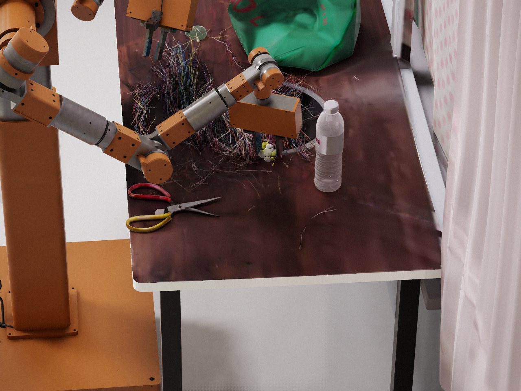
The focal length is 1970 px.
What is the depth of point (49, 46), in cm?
428.5
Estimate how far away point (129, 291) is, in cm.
499.9
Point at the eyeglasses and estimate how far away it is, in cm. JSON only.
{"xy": [199, 33], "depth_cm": 505.5}
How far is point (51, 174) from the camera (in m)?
4.577
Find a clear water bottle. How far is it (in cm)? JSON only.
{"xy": [332, 172], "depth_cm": 450.9}
